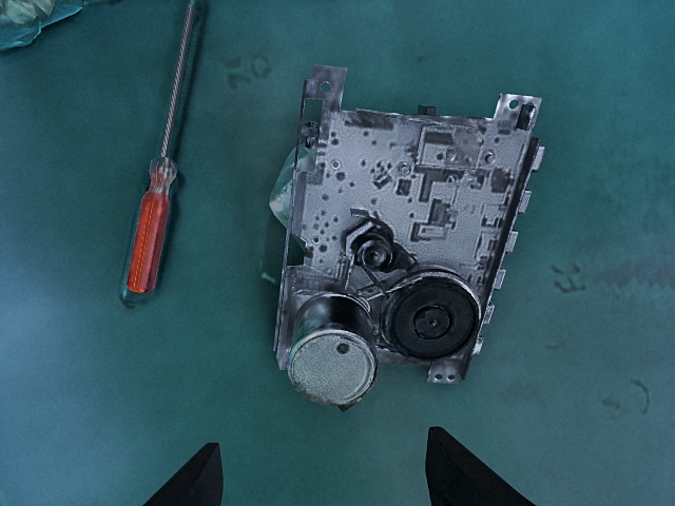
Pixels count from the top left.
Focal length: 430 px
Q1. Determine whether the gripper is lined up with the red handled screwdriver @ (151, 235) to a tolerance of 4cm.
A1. no

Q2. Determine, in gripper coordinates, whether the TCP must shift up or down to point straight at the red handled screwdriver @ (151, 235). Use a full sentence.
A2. In gripper coordinates, the vertical direction toward the red handled screwdriver @ (151, 235) is up.

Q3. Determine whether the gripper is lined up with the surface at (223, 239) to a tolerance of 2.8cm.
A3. no

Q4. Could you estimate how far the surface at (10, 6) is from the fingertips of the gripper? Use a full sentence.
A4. The distance from the fingertips to the surface at (10, 6) is 20.4cm.

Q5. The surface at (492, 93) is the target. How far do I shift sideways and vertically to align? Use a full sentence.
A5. Depth aside, aligning with the surface at (492, 93) needs a move of 7.9cm to the right and 8.5cm up.

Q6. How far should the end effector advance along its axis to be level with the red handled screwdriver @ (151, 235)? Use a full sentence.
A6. The forward distance from the fingertips along the tool axis to the red handled screwdriver @ (151, 235) is 9.0cm.

